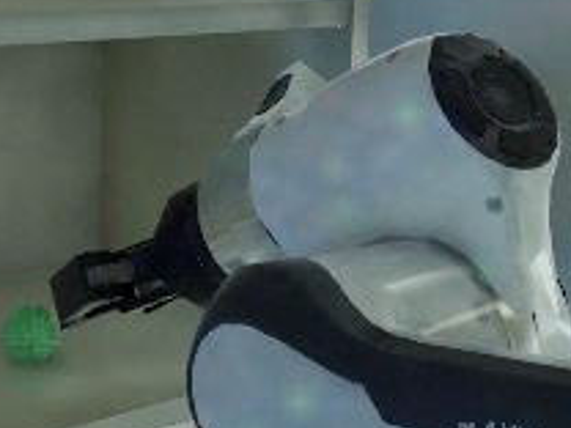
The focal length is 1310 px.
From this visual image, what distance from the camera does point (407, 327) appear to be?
0.524 meters

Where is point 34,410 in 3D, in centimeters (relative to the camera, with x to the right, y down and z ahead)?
(-15.6, 12.1, 81.9)

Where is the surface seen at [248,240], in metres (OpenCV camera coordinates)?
(-0.018, 0.012, 0.643)

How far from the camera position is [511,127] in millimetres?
555

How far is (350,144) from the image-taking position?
0.575 meters

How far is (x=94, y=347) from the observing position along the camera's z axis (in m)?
0.933

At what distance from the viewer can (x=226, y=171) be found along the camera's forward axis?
2.155ft

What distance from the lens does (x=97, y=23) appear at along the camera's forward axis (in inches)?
29.56

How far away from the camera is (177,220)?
2.294 ft

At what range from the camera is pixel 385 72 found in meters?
0.568
